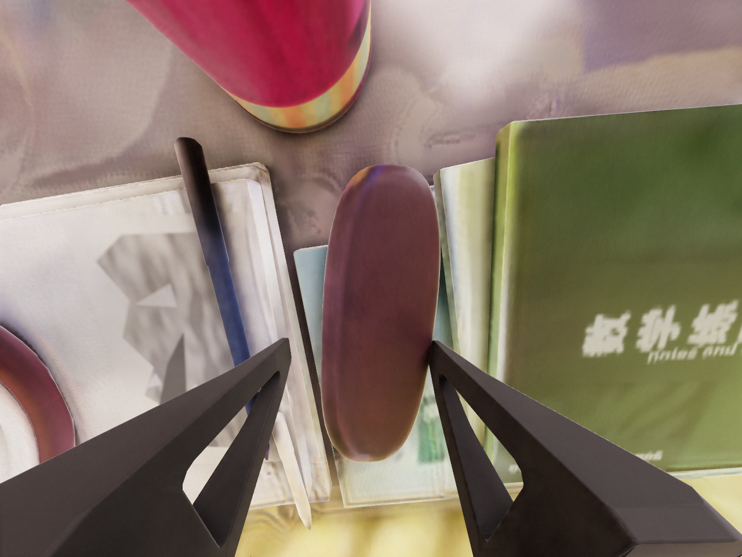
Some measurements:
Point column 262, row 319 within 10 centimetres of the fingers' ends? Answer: Yes.
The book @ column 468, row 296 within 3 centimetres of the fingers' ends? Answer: No.
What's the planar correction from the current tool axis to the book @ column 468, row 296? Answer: Right 5.7 centimetres; up 2.0 centimetres.
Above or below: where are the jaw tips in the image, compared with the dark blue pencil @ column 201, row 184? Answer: Below.
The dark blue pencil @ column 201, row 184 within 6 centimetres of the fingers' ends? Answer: No.
